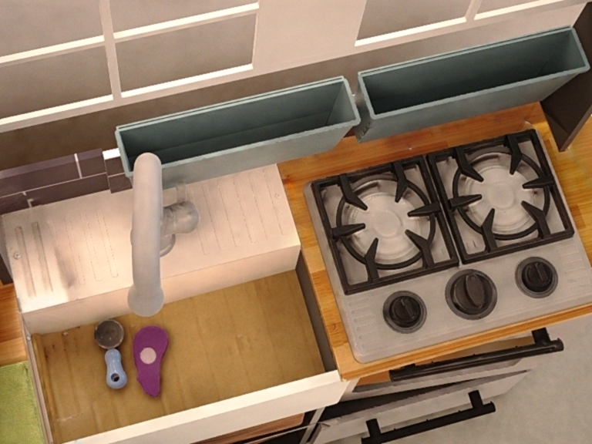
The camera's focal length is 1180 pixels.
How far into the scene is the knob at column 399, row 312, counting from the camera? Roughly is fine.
approximately 1.3 meters
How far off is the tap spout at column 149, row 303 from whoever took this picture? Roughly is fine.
approximately 1.1 meters
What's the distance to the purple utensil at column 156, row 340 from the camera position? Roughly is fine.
approximately 1.4 meters
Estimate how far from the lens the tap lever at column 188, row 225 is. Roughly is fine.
approximately 1.3 meters
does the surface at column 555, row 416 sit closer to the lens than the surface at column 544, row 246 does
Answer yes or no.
no
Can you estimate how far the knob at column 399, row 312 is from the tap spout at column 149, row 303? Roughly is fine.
approximately 0.3 meters
